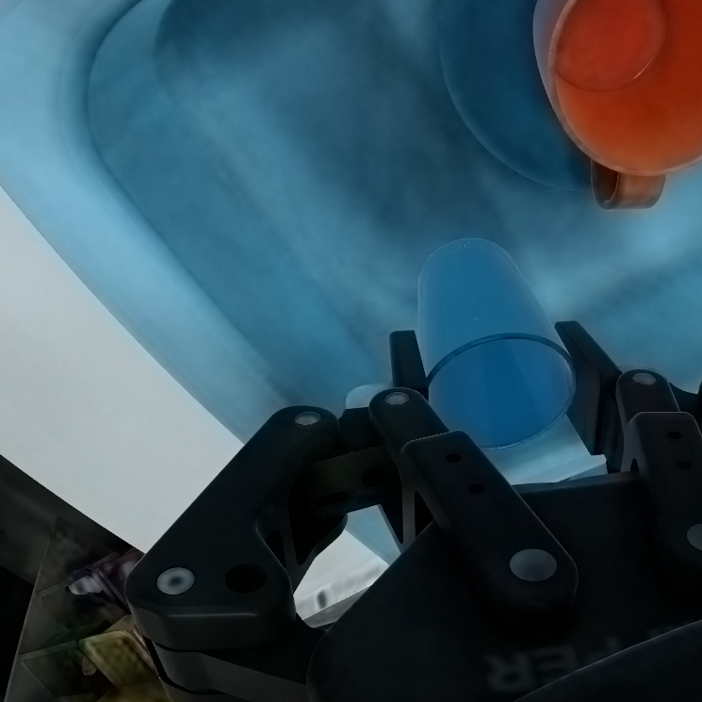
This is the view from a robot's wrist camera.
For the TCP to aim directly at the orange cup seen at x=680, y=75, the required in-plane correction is 5.7 cm to the right and 8.1 cm up.
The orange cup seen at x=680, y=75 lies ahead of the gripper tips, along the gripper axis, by 1.0 cm.
